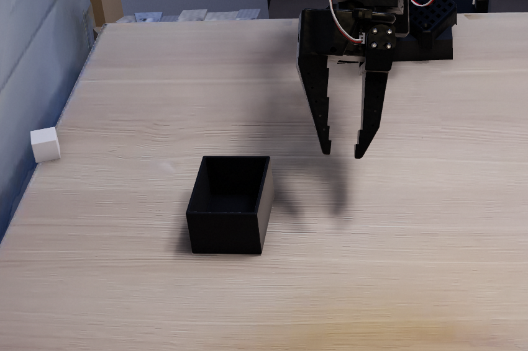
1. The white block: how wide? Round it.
I'd put it at 0.02 m.
